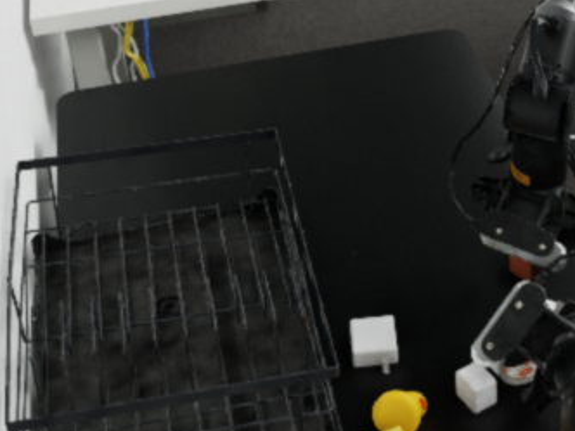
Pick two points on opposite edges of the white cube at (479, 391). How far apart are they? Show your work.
True span ≈ 4.9 cm
Edge pixels: (458, 370), (493, 404)
Span in pixels = √((493 - 458)² + (404 - 370)²) = 49 px
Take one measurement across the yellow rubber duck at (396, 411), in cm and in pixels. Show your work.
True span ≈ 4.8 cm
Edge pixels: (374, 406), (422, 417)
Span in pixels = √((422 - 374)² + (417 - 406)²) = 49 px
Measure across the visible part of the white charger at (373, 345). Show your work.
True span ≈ 4.6 cm
Edge pixels: (351, 348), (396, 343)
Span in pixels = √((396 - 351)² + (348 - 343)²) = 45 px
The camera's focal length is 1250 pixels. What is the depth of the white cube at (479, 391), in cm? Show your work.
Distance = focal length · true span / span in pixels = 1250 · 4.9 / 49 = 125.0 cm
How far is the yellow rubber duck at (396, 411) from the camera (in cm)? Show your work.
Distance = focal length · true span / span in pixels = 1250 · 4.8 / 49 = 122.4 cm
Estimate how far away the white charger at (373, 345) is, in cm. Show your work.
Distance = focal length · true span / span in pixels = 1250 · 4.6 / 45 = 127.8 cm
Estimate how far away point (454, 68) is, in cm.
178.6
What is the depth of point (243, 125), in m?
1.685
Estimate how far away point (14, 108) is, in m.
1.571
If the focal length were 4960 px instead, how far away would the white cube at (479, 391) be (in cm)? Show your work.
Distance = focal length · true span / span in pixels = 4960 · 4.9 / 49 = 496.0 cm
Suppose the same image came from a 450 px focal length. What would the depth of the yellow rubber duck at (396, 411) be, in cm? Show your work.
Distance = focal length · true span / span in pixels = 450 · 4.8 / 49 = 44.1 cm
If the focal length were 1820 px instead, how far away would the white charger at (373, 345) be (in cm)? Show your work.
Distance = focal length · true span / span in pixels = 1820 · 4.6 / 45 = 186.0 cm
